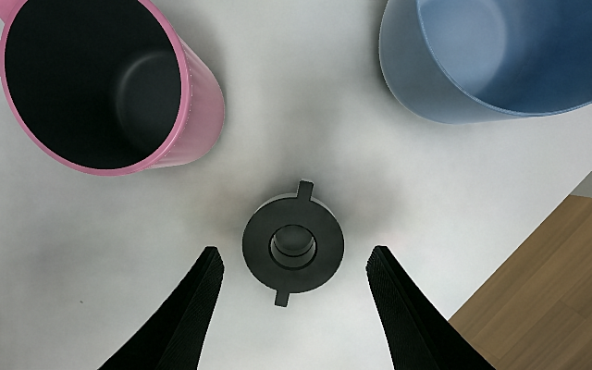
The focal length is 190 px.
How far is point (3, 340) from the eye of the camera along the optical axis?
6.78 inches

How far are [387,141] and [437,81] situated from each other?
0.057 m

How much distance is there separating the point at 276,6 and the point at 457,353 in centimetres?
19.9

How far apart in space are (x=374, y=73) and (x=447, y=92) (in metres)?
0.062

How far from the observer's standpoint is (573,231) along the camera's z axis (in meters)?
0.919

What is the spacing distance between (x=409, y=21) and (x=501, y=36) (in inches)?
3.95

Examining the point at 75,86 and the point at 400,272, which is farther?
the point at 75,86

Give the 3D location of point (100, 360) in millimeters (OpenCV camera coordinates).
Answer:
(-176, 158, 174)

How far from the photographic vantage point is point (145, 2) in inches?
3.23

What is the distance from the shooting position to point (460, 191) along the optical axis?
14.7 cm

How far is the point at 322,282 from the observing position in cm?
13.0

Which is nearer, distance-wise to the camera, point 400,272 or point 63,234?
point 400,272

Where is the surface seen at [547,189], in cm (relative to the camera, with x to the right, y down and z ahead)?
(19.0, 0.3, 14.6)

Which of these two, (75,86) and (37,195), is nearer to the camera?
(75,86)

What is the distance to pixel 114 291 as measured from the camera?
6.44 inches

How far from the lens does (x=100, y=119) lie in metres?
0.127

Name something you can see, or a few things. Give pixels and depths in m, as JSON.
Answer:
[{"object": "collar", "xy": [258, 257], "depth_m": 0.128}]

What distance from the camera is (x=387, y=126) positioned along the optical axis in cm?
14.1
